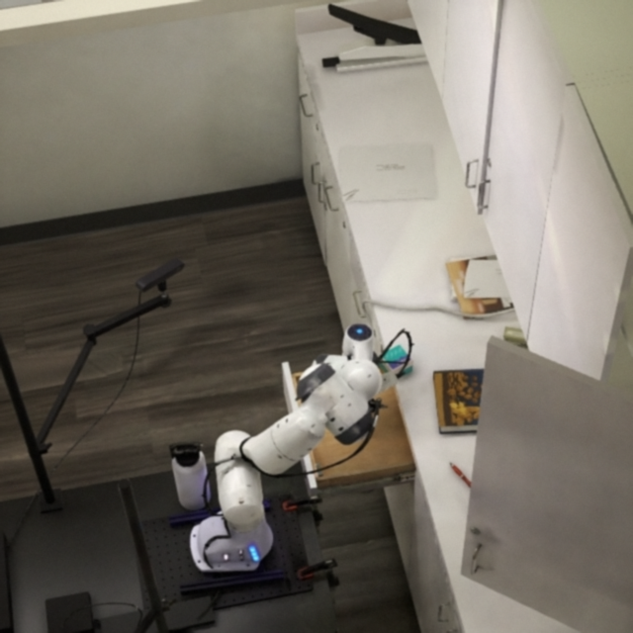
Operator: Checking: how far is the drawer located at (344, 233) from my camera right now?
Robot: around 4.81 m
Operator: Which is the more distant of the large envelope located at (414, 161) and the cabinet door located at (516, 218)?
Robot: the large envelope
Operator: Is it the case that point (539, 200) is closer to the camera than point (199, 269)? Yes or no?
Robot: yes
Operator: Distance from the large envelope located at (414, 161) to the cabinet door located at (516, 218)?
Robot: around 1.19 m
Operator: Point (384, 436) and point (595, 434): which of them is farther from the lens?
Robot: point (384, 436)
